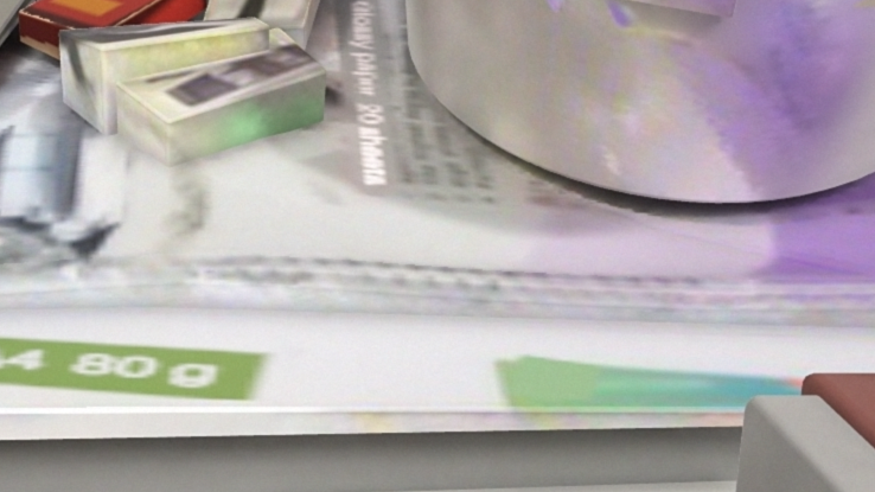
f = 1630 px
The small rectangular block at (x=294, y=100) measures 1.5 cm across.
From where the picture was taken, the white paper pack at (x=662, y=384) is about 25.2 cm away.
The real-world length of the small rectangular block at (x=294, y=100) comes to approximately 3.7 cm.
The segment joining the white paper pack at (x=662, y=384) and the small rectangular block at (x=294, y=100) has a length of 7.8 cm.
